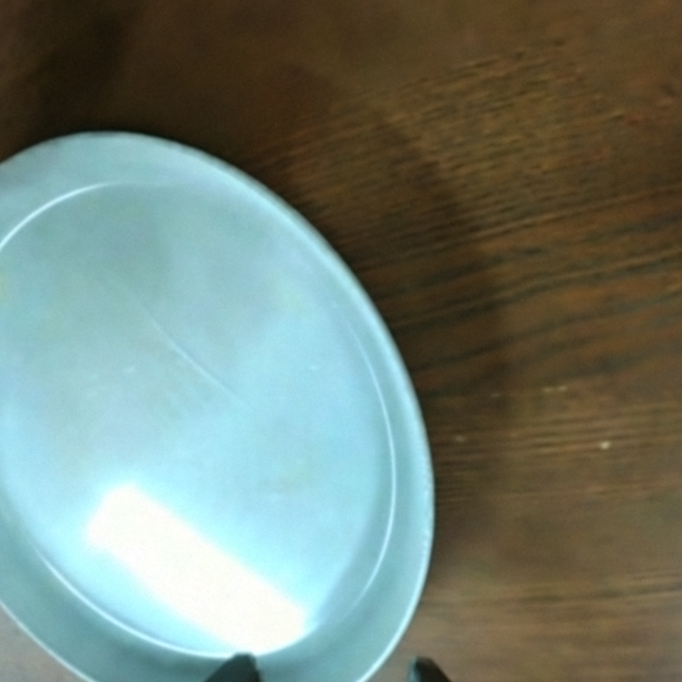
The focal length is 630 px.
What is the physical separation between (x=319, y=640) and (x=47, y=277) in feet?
0.455

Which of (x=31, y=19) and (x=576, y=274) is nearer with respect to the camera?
(x=576, y=274)

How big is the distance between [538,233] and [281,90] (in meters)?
0.070

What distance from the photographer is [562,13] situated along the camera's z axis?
12.3 cm

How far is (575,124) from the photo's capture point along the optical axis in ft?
0.420

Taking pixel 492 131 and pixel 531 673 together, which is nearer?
pixel 492 131

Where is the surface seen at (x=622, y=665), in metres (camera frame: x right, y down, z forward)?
(0.082, 0.090, 0.150)

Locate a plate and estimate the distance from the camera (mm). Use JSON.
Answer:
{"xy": [230, 479], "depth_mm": 172}

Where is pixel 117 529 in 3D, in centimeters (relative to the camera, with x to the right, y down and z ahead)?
(-7.4, 6.1, 19.2)

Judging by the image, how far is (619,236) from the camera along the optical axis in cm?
13.0

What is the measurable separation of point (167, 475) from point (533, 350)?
0.110 meters

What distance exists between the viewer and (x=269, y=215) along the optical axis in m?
0.147

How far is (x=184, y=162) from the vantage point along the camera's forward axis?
0.470 ft

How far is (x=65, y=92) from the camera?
0.166 m

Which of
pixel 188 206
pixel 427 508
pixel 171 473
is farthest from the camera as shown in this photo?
pixel 171 473

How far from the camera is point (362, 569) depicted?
165 mm

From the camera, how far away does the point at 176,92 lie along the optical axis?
156mm

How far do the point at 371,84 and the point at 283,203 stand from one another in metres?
0.039
